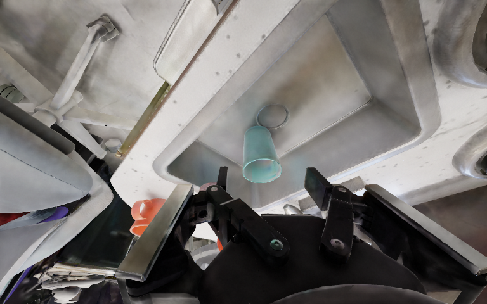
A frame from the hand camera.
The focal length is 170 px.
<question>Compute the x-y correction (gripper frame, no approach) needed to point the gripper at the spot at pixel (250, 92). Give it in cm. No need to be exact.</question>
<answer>I'd say 1 centimeter to the left and 7 centimeters up.</answer>
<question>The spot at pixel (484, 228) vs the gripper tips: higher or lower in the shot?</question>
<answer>The spot at pixel (484, 228) is lower in the shot.</answer>
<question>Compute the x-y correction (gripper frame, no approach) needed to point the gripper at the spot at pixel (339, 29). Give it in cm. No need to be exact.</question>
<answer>Go 7 centimeters to the right and 13 centimeters up.</answer>
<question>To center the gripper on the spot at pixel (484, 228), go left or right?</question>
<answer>The spot at pixel (484, 228)? right.</answer>
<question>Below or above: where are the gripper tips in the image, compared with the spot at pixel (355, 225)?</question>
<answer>In the image, the gripper tips are above the spot at pixel (355, 225).</answer>
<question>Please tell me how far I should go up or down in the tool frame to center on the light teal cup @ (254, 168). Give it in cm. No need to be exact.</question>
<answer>In gripper coordinates, the vertical correction needed to align with the light teal cup @ (254, 168) is 3 centimeters down.</answer>
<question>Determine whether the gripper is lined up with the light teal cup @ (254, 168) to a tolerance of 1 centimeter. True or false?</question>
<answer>false</answer>
